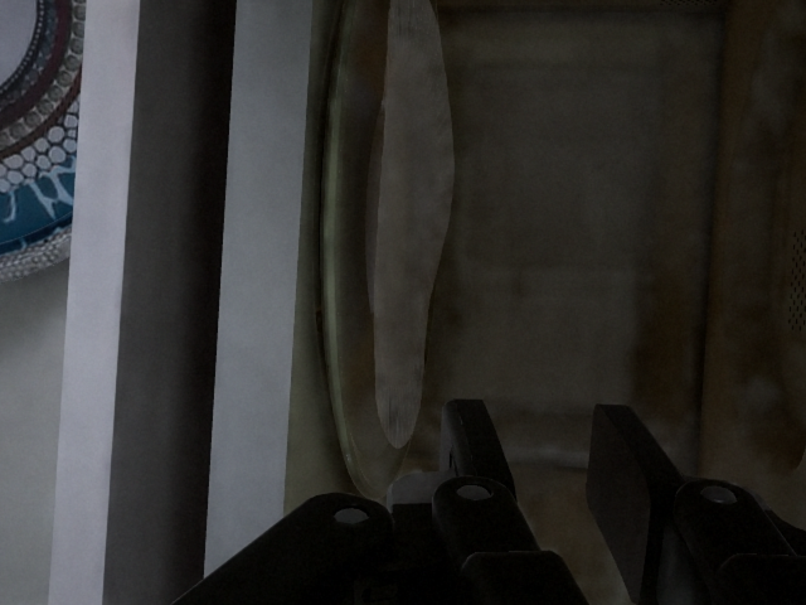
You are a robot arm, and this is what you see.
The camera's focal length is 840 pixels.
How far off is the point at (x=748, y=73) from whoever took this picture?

About 470 mm.

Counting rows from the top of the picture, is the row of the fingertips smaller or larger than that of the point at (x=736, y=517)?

Smaller.

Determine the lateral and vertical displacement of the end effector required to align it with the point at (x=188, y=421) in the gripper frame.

102 mm to the left and 59 mm down.

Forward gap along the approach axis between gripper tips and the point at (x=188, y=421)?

About 153 mm.

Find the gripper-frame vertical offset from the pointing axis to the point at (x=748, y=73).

71 mm up.

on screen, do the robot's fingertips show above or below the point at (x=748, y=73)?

Below.

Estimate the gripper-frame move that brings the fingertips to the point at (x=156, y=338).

106 mm to the left, 19 mm down and 133 mm forward.

